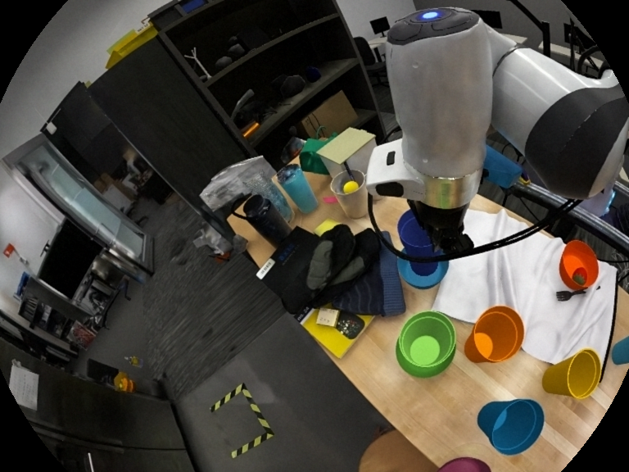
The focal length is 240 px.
Between the blue knit cloth @ (379, 283) and the blue cup @ (495, 418), the nearer to the camera turns out to be the blue cup.
In camera coordinates, the dark flask @ (254, 208) has a depth of 61.5 cm.
In the depth comparison of the black gloves @ (338, 269) and the light green cup @ (423, 337), the closer one is the light green cup.
Of the beige cup @ (351, 192) and the spot at pixel (377, 179), the more remote from the camera is the beige cup @ (351, 192).
